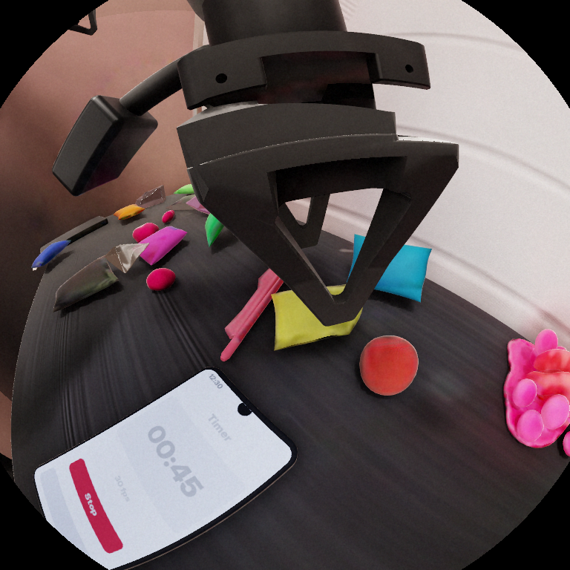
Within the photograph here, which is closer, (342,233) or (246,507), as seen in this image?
(246,507)

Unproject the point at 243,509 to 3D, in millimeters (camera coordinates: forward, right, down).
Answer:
(63, -17, 95)

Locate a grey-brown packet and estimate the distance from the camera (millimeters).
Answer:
(78, 289), 156 millimeters

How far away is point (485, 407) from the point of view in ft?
0.29

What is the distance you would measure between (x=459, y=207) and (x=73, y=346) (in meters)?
0.34

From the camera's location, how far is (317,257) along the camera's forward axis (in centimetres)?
22.9

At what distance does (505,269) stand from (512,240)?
0.086ft

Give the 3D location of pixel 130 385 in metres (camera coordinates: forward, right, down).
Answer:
(0.109, -0.093, 0.061)

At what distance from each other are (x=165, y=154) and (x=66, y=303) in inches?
17.67

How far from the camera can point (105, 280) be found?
0.17m

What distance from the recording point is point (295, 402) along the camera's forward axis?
10.9 centimetres

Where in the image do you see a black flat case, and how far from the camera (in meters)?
(90, 225), 0.334 meters

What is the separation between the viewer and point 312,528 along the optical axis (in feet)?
0.18

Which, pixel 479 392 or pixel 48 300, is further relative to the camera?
pixel 48 300

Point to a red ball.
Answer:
(387, 357)

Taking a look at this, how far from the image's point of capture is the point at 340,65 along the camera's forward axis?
0.04 metres

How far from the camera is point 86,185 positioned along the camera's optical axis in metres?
0.07

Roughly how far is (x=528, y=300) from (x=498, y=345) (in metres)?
0.05

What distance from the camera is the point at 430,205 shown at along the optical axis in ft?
0.18

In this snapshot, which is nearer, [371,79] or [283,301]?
[371,79]

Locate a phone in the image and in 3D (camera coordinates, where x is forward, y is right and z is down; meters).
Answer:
[182, 459], at (0.074, -0.045, 0.076)
